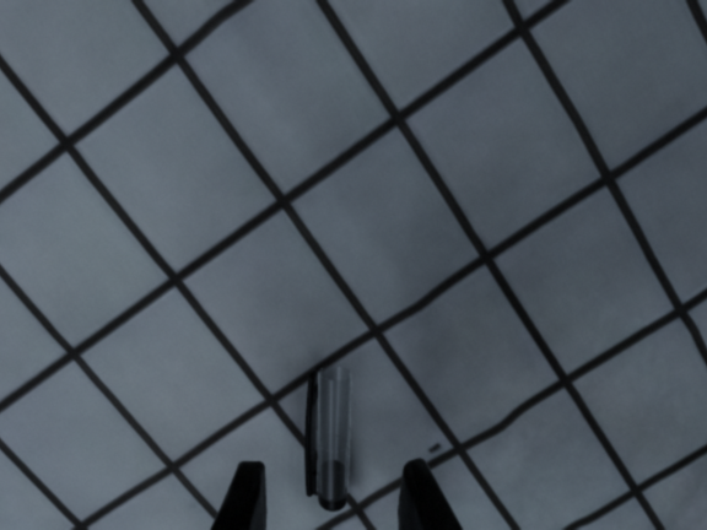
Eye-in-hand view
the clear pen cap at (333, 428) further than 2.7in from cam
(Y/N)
Y.
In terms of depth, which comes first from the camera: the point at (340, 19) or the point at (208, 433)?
The point at (340, 19) is closest.
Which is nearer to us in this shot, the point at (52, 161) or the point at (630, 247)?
The point at (52, 161) is nearer the lens.
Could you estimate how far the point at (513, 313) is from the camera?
It's 5.5in away.
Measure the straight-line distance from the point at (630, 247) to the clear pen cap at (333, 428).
Roughly 3.9in in a straight line.
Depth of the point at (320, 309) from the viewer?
I'd say 5.3in.
